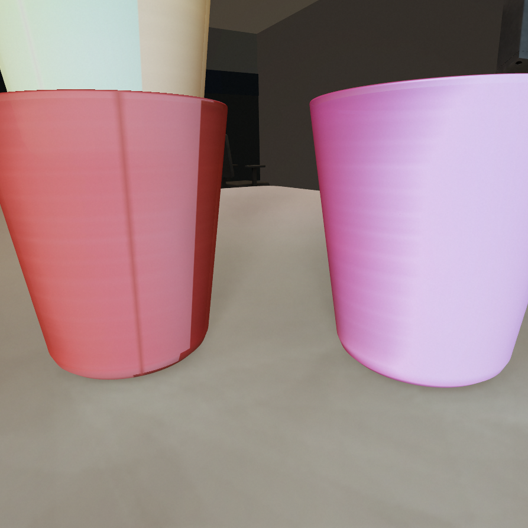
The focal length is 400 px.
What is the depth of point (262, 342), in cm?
15.0
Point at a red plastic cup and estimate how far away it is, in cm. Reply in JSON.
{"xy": [112, 260], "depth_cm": 10.8}
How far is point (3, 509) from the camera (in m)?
0.081
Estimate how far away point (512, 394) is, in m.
0.114
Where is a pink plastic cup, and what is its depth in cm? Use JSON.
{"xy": [442, 239], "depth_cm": 9.8}
